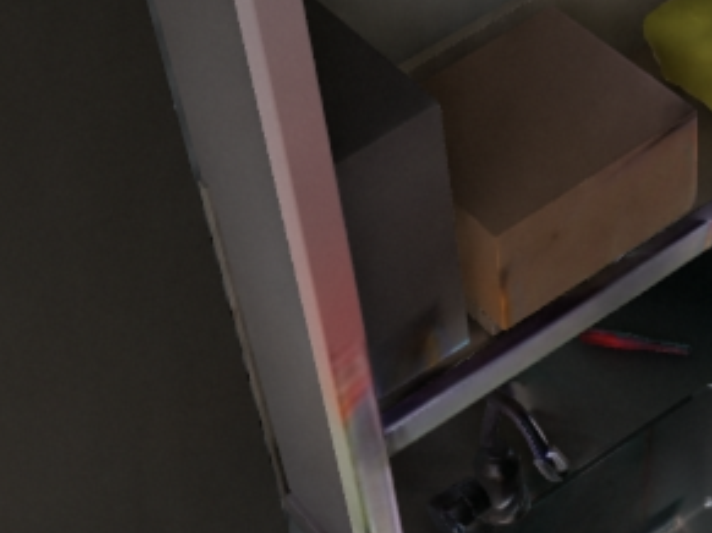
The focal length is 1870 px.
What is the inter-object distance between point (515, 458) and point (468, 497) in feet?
0.18

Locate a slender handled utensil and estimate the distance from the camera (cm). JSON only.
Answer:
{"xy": [610, 341], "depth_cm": 184.7}

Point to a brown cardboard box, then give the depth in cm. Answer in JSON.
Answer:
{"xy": [549, 91], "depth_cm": 149.5}

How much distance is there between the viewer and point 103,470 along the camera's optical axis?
1620mm

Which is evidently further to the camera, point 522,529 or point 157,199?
point 522,529

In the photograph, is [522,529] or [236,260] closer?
[236,260]

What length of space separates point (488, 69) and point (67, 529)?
54.5cm

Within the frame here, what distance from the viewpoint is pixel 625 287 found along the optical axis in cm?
153.3

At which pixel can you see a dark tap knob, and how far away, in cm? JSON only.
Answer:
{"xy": [461, 497], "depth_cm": 169.5}

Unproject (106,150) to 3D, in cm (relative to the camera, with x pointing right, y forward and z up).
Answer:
(-18.8, 139.8, 8.8)

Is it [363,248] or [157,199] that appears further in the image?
[157,199]

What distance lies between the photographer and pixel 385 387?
4.824 feet

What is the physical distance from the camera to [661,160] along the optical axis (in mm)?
1471

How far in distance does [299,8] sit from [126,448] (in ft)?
1.99

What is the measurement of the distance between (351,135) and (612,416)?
2.001 feet

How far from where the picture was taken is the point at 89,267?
1.46m

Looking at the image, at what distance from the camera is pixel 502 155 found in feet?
4.77

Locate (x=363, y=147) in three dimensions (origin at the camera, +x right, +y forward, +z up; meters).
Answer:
(0.005, 1.288, 0.082)

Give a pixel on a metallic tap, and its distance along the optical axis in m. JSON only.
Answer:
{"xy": [505, 480], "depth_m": 1.692}

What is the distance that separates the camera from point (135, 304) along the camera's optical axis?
1.52 meters

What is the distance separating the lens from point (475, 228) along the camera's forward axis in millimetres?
1419
